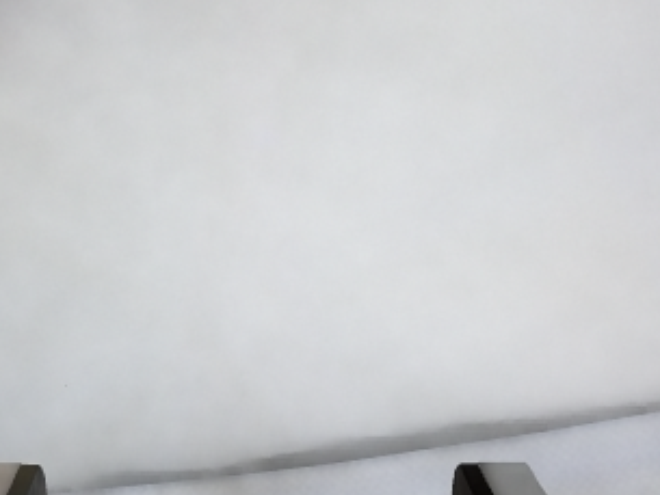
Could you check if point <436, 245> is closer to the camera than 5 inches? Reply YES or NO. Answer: NO
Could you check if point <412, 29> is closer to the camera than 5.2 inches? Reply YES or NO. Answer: NO
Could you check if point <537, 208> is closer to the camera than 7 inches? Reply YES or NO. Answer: NO
